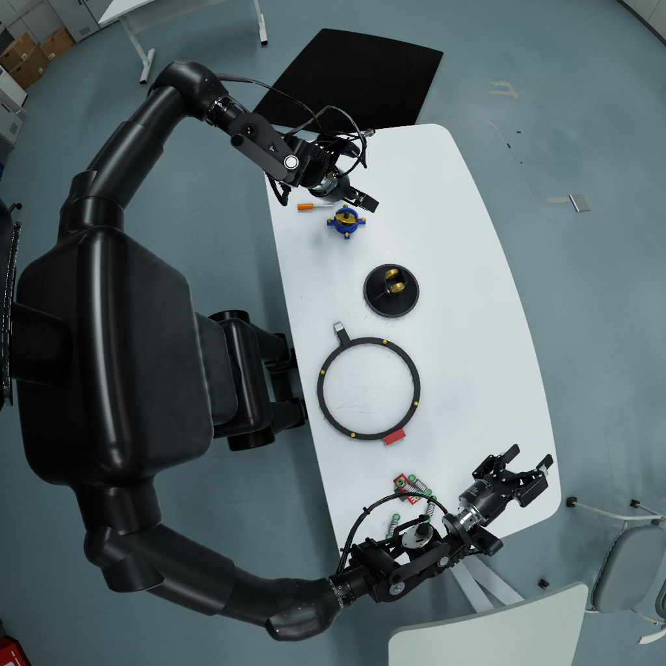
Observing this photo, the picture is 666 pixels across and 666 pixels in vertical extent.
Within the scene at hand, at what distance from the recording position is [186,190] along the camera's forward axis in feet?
5.808

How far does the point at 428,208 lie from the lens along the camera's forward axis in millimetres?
848

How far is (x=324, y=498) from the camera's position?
141.1 centimetres

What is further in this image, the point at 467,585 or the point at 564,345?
the point at 564,345

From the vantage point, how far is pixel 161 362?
364 mm

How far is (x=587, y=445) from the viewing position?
4.490ft

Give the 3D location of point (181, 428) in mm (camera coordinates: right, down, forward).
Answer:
(-177, 112, 366)

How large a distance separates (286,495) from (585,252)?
2.031 meters

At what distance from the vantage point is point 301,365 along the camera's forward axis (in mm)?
785

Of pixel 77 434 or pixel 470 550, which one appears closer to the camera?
pixel 77 434

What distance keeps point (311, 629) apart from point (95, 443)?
366mm

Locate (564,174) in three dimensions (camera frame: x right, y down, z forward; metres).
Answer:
(1.451, -0.994, 1.677)

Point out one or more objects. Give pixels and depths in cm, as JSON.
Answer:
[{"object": "ring", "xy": [389, 435], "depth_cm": 72.2}, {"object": "chair", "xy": [621, 572], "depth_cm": 81.6}, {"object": "housing", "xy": [350, 227], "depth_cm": 81.4}, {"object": "desk stand", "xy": [385, 281], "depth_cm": 75.7}]

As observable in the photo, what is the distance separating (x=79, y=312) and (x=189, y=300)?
0.202 metres

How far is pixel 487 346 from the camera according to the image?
769mm

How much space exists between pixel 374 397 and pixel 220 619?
1586mm

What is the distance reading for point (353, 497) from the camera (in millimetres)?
718
